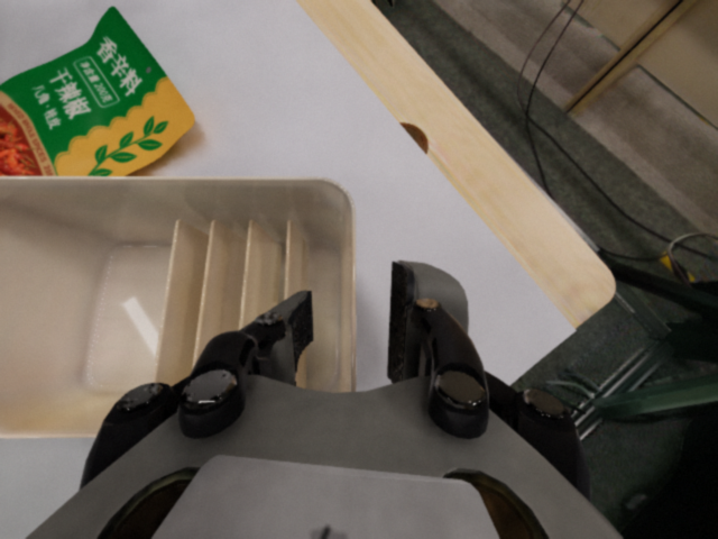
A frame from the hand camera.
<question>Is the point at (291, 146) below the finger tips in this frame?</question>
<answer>No.</answer>
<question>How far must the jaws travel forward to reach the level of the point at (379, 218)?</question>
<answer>11.5 centimetres.</answer>
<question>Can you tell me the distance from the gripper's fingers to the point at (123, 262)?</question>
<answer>22.3 centimetres.</answer>
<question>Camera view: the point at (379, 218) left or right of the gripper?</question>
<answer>Right.</answer>
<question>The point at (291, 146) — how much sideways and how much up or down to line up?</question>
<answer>Left: 6.5 centimetres; up: 9.9 centimetres.</answer>
